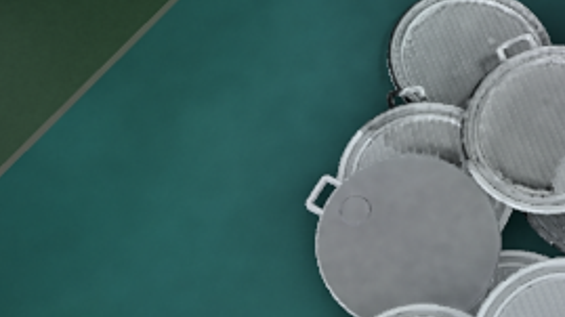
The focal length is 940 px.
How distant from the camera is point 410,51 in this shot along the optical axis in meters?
0.24

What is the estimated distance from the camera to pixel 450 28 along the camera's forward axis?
0.24 meters

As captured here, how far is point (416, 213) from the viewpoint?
0.700 feet

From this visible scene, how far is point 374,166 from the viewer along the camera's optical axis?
0.22 metres

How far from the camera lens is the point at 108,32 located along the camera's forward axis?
2.800 ft

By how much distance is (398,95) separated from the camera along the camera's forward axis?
0.23 metres

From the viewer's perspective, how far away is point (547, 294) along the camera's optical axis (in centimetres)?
19.1

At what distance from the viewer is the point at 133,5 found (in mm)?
864

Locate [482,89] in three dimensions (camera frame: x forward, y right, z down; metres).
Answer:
(0.221, 0.047, -0.017)

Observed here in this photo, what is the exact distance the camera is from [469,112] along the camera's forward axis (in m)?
0.22
